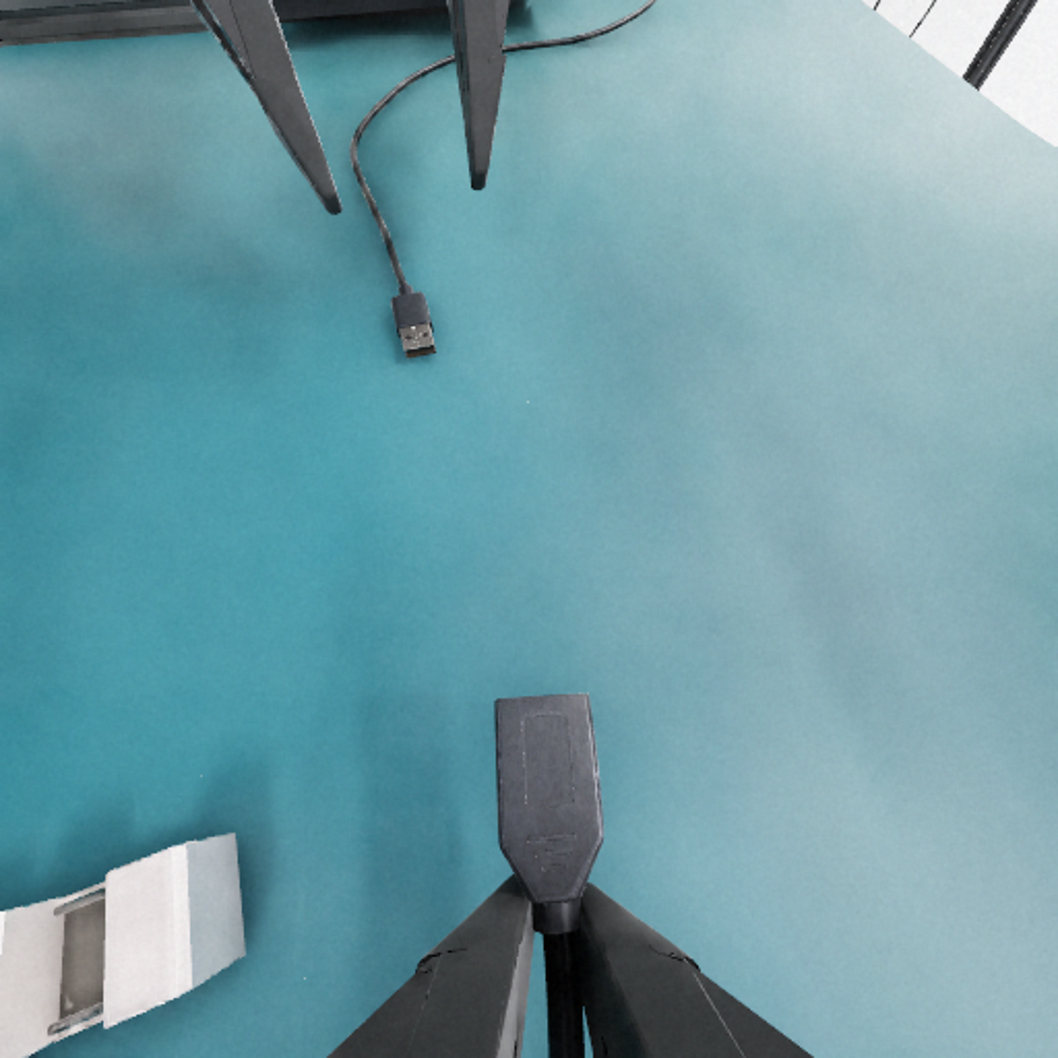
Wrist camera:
Q1. is the black connector at 534,844 thinner than 4 centimeters across
Return a boolean.
A1. True

